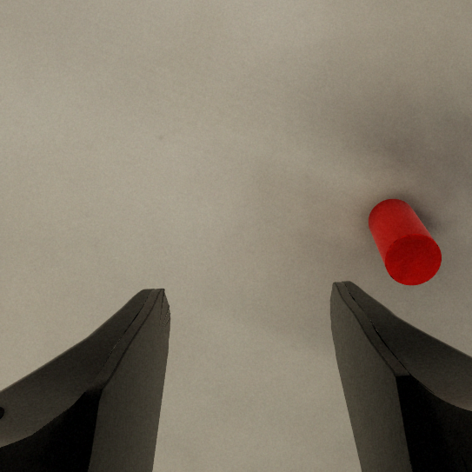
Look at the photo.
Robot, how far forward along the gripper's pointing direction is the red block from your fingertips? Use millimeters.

About 68 millimeters.

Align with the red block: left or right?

Right.

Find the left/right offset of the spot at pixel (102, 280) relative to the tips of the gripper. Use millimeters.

Left 82 millimeters.

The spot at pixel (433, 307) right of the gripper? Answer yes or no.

Yes.

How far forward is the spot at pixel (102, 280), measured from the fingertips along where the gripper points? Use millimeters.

About 95 millimeters.

